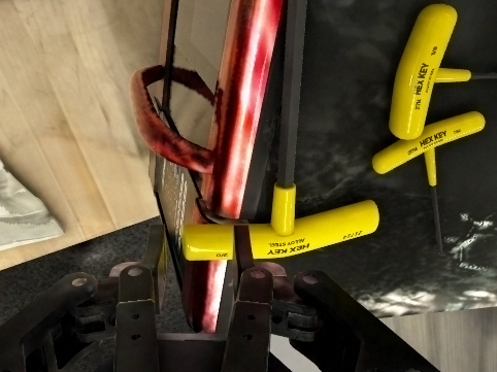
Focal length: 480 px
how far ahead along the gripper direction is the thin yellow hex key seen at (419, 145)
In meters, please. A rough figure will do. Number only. 0.10
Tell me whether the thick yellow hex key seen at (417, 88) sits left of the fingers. nope
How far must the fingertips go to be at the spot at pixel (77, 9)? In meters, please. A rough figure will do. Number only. 0.37
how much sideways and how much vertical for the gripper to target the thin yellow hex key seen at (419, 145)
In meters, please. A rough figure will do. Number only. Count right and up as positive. [0.14, 0.02]
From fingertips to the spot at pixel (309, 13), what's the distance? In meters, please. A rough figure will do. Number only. 0.14
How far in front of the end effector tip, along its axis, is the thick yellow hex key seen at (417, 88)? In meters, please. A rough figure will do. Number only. 0.08
